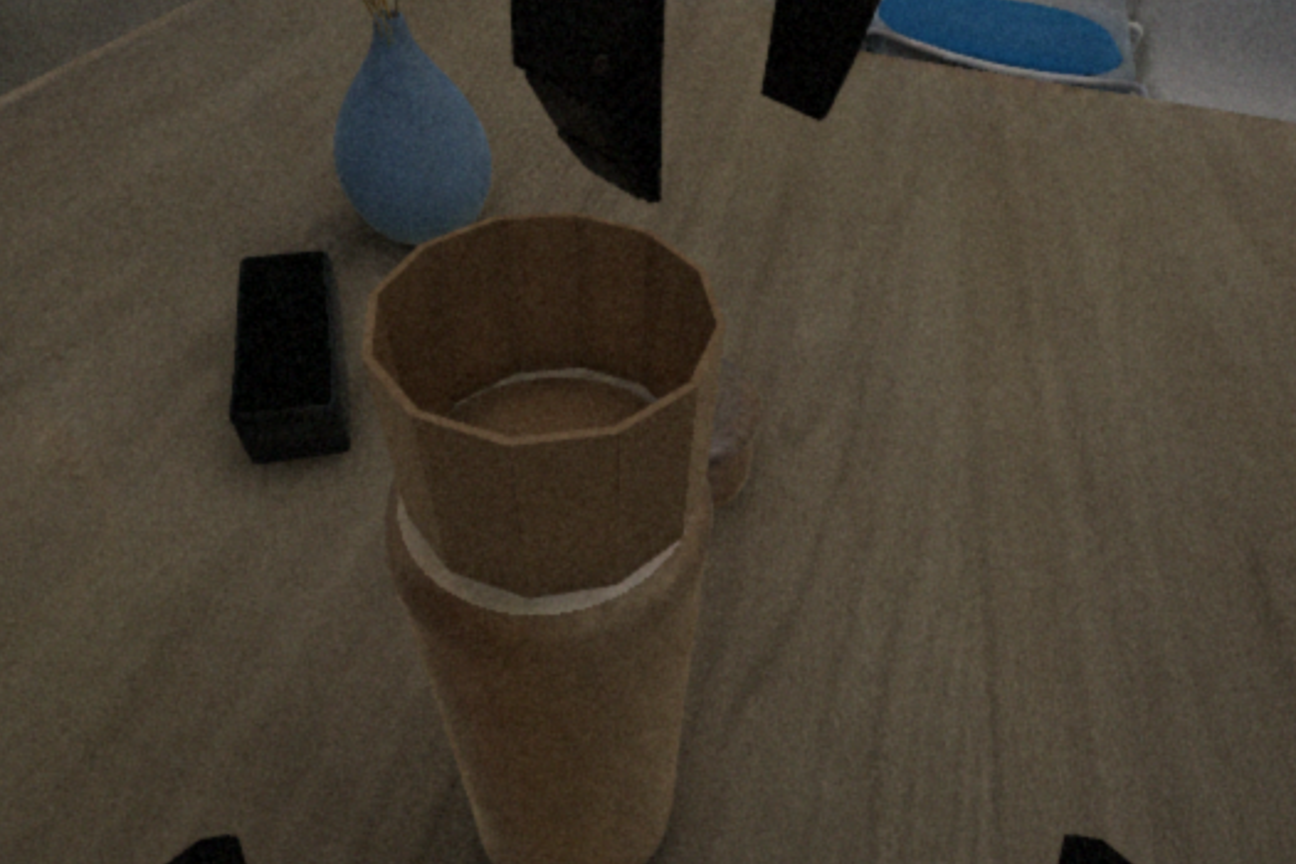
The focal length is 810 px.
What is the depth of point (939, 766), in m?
0.287
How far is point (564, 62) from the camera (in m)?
0.192
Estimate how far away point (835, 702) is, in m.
0.301
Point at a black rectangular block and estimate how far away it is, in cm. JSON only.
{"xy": [275, 354], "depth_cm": 36.3}
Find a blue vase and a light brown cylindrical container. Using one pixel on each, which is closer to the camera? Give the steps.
Blue vase: at (388, 169), depth: about 42.5 cm
Light brown cylindrical container: at (556, 564), depth: about 13.2 cm
Comparison: 13.2 < 42.5
Closer to the camera: light brown cylindrical container
